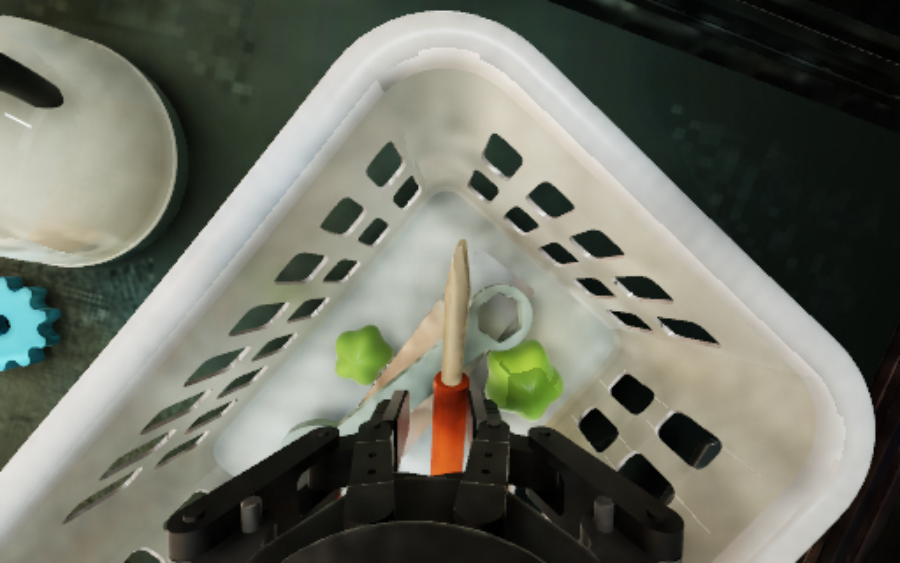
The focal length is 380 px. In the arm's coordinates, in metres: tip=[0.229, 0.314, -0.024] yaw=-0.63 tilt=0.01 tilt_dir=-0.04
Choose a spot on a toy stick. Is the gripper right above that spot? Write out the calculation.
Toy stick: pixel (449, 410)
Going straight down, the gripper lands at: (438, 405)
Gap right in the picture ~ 0.006 m
Gap up in the picture ~ -0.002 m
Picture right, in the arm's axes = (cos(yaw), sin(yaw)) = (cos(-0.63), sin(-0.63)) = (0.808, -0.589)
Picture up, in the arm's axes = (-sin(yaw), cos(yaw)) = (0.589, 0.808)
Move = gap right * picture right + gap up * picture up = 0.006 * (0.808, -0.589) + (-0.002) * (0.589, 0.808) = (0.004, -0.005) m
Target = tip + move = (0.229, 0.314) + (0.004, -0.005) = (0.233, 0.309) m
Distance to move = sqrt(0.004**2 + (-0.005)**2) = 0.006 m
Lined up (within 0.02 m)? 0.006 < 0.02, so yes
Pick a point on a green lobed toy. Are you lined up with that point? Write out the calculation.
Green lobed toy: pixel (361, 358)
Going straight down, the gripper lands at: (438, 405)
Gap right in the picture ~ -0.041 m
Gap up in the picture ~ 0.023 m
Picture right, in the arm's axes = (cos(yaw), sin(yaw)) = (cos(-0.63), sin(-0.63)) = (0.808, -0.589)
Picture up, in the arm's axes = (-sin(yaw), cos(yaw)) = (0.589, 0.808)
Move = gap right * picture right + gap up * picture up = -0.041 * (0.808, -0.589) + 0.023 * (0.589, 0.808) = (-0.020, 0.043) m
Target = tip + move = (0.229, 0.314) + (-0.020, 0.043) = (0.209, 0.357) m
Distance to move = sqrt((-0.020)**2 + 0.043**2) = 0.047 m
Lined up (within 0.02 m)? 0.047 >= 0.02, so no
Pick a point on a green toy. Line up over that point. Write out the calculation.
Green toy: pixel (517, 384)
Going straight down, the gripper lands at: (438, 405)
Gap right in the picture ~ 0.042 m
Gap up in the picture ~ 0.011 m
Picture right, in the arm's axes = (cos(yaw), sin(yaw)) = (cos(-0.63), sin(-0.63)) = (0.808, -0.589)
Picture up, in the arm's axes = (-sin(yaw), cos(yaw)) = (0.589, 0.808)
Move = gap right * picture right + gap up * picture up = 0.042 * (0.808, -0.589) + 0.011 * (0.589, 0.808) = (0.040, -0.016) m
Target = tip + move = (0.229, 0.314) + (0.040, -0.016) = (0.269, 0.298) m
Distance to move = sqrt(0.040**2 + (-0.016)**2) = 0.043 m
Already lined up (within 0.02 m)? 0.043 >= 0.02, so no
